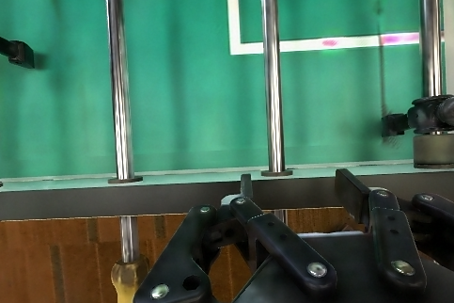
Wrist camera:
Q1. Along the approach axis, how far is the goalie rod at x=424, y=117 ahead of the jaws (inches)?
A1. Approx. 2.1 inches.

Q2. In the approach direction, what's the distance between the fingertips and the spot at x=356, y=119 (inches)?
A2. Approx. 5.4 inches.

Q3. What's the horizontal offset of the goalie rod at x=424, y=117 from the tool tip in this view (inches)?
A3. Right by 5.1 inches.

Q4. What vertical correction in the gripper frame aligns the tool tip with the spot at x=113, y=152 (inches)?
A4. Down by 0.9 inches.

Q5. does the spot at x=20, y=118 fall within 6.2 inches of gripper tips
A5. No.

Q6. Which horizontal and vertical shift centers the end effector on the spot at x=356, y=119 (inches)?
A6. Right by 4.3 inches / up by 0.8 inches.

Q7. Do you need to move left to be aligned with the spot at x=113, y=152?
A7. Yes.

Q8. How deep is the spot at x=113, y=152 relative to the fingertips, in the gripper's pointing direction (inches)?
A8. Approx. 5.2 inches.

